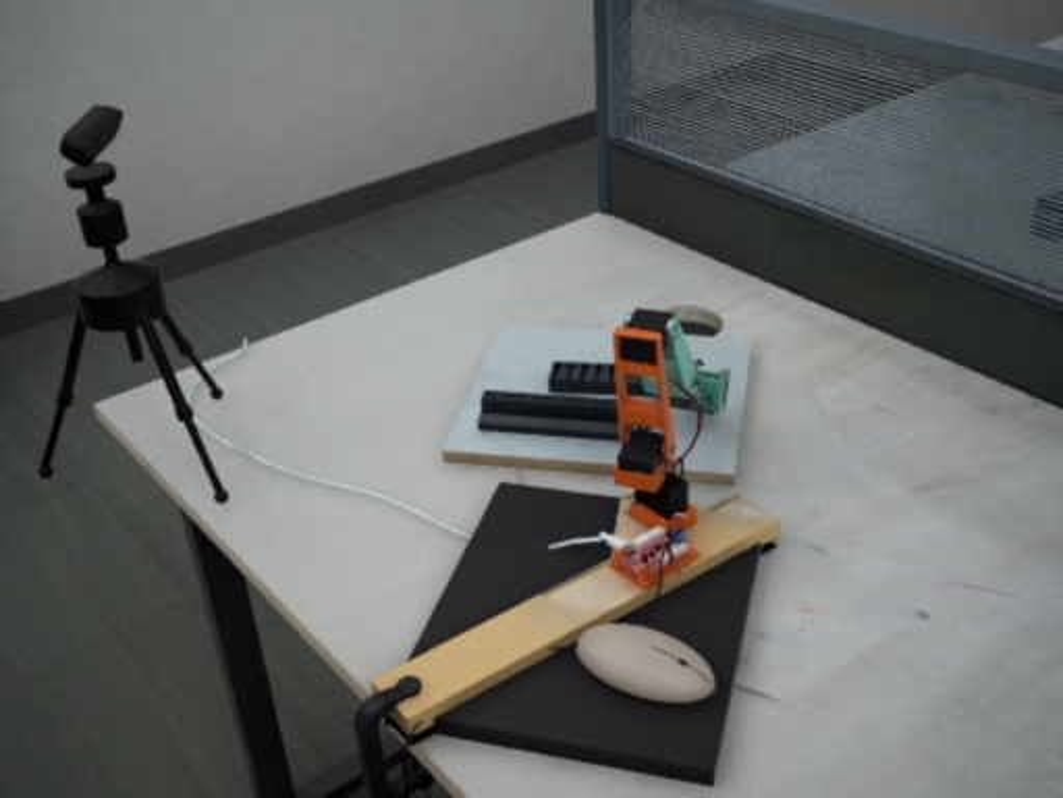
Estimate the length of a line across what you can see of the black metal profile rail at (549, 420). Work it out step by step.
Real span ~ 4.3 cm
Endpoints: (548, 436), (551, 395)
Apparent span = sqrt((551 - 548)**2 + (436 - 395)**2) = 41 px
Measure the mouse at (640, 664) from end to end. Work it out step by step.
Real span ~ 11.2 cm
Endpoints: (577, 643), (716, 689)
Apparent span = sqrt((716 - 577)**2 + (689 - 643)**2) = 146 px
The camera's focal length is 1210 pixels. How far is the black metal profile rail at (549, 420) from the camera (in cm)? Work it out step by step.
Depth = focal length * real span / apparent span = 1210 * 4.3 / 41 = 126.9 cm
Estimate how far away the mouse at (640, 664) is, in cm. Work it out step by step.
Depth = focal length * real span / apparent span = 1210 * 11.2 / 146 = 92.8 cm
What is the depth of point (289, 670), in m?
2.039
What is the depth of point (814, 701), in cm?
92.4
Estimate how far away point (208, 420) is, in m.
1.309
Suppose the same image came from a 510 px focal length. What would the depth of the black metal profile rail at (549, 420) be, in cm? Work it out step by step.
Depth = focal length * real span / apparent span = 510 * 4.3 / 41 = 53.5 cm
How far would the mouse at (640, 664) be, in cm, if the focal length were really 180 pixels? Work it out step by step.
Depth = focal length * real span / apparent span = 180 * 11.2 / 146 = 13.8 cm
